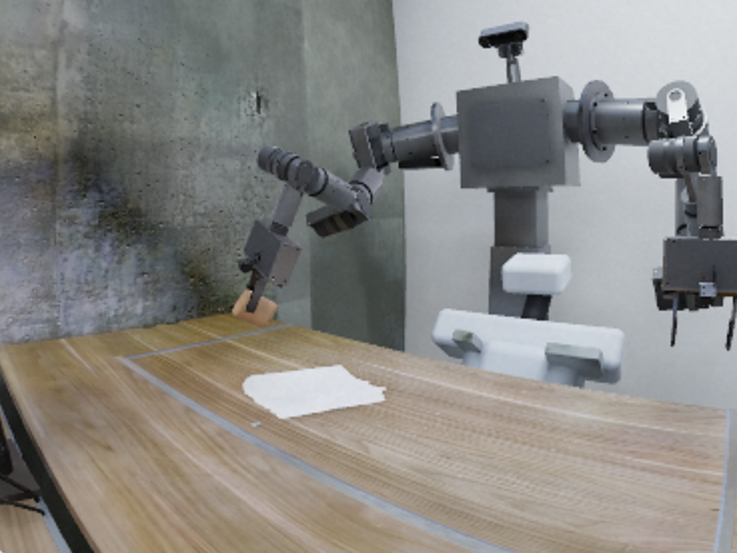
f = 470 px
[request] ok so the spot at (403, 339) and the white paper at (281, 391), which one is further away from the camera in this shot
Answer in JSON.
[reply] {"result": "spot at (403, 339)"}
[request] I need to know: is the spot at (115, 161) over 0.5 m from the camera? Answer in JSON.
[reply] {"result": true}
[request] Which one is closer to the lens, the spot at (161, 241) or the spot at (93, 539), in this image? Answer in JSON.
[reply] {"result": "spot at (93, 539)"}
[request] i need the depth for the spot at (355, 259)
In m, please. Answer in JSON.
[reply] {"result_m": 1.789}
